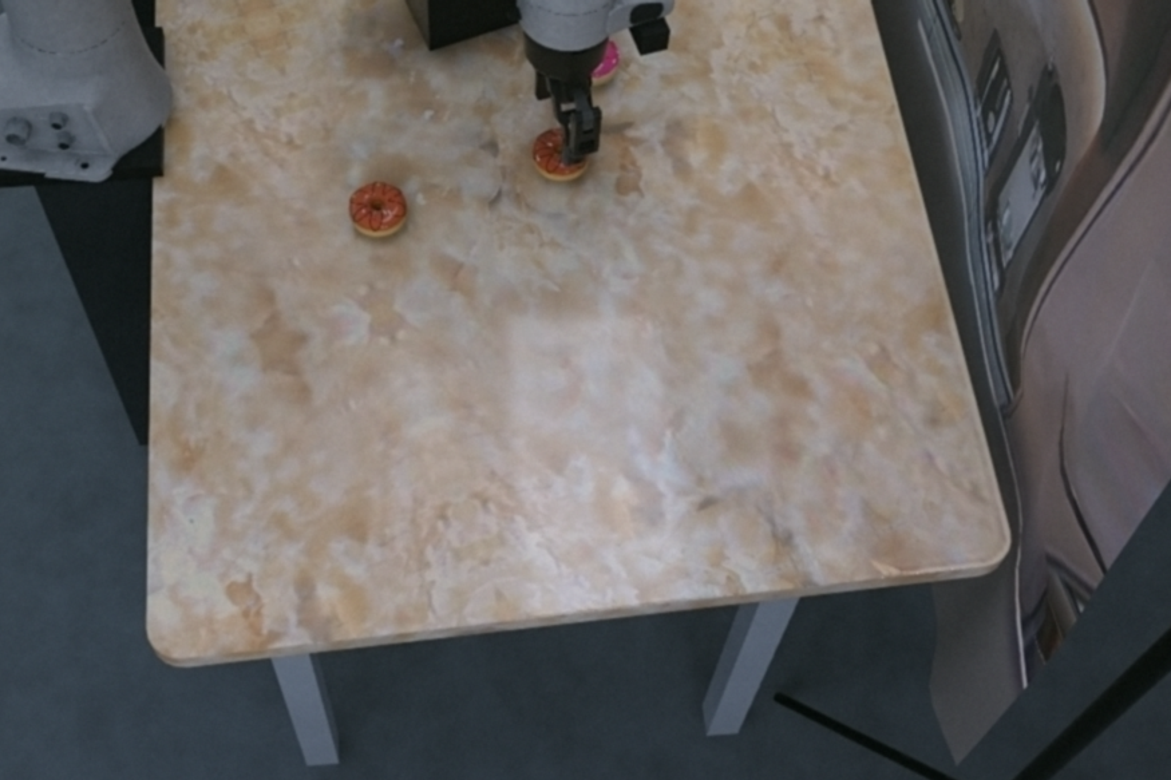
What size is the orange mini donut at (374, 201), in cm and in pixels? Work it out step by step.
Real size: about 5.3 cm
Edge pixels: (349, 210), (406, 210)
Size in pixels = 406 - 349 = 57 px
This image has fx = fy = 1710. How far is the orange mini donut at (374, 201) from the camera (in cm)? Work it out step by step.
Depth = focal length * real size / size in pixels = 1710 * 5.3 / 57 = 159.0 cm
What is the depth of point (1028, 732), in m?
2.17
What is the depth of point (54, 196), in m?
1.69
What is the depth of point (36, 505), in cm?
229.9
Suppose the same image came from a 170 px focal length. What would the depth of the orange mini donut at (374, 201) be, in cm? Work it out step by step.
Depth = focal length * real size / size in pixels = 170 * 5.3 / 57 = 15.8 cm
